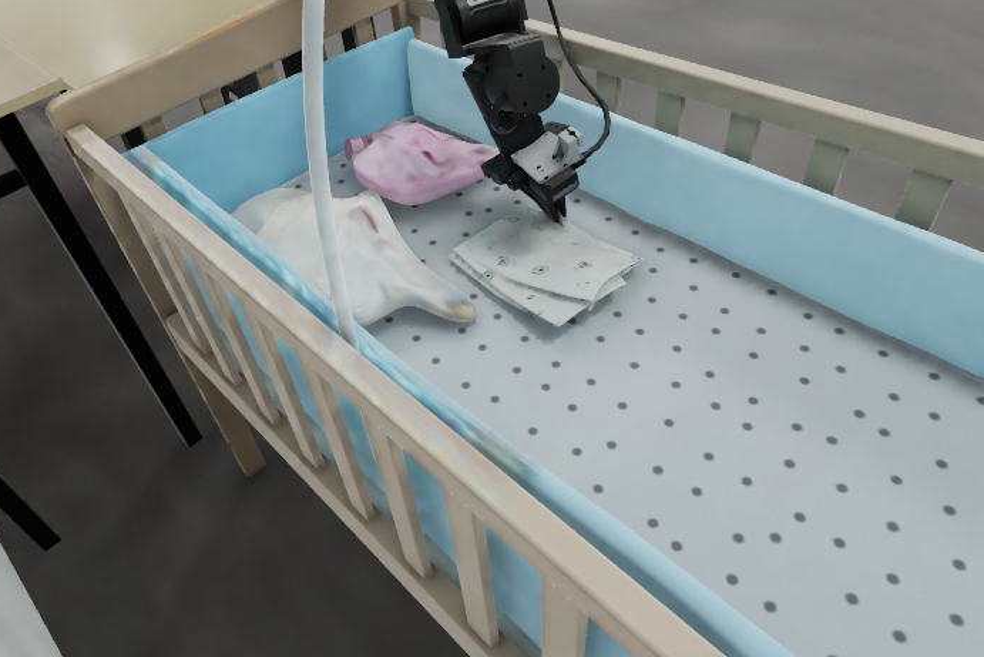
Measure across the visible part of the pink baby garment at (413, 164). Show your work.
Real span ~ 18.4 cm
Endpoints: (344, 142), (472, 183)
Span in pixels = sqrt((472 - 344)**2 + (183 - 142)**2) = 134 px
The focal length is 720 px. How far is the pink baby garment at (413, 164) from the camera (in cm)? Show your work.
Distance = focal length * real span / span in pixels = 720 * 18.4 / 134 = 98.9 cm
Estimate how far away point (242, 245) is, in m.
0.690
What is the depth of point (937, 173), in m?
0.632
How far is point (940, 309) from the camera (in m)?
0.654
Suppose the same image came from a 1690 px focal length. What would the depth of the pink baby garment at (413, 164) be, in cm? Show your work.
Distance = focal length * real span / span in pixels = 1690 * 18.4 / 134 = 232.1 cm
